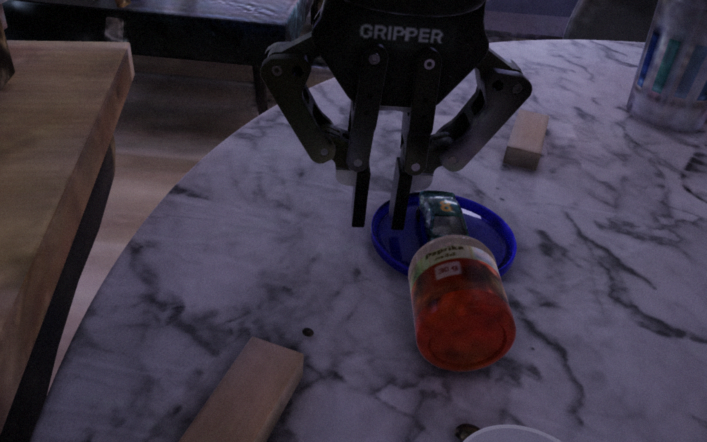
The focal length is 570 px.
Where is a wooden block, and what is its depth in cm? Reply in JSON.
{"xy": [270, 382], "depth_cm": 23.1}
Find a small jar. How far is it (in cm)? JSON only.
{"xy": [442, 277], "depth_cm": 25.3}
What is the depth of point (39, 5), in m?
1.71
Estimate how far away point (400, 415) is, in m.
0.24
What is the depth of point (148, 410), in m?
0.23
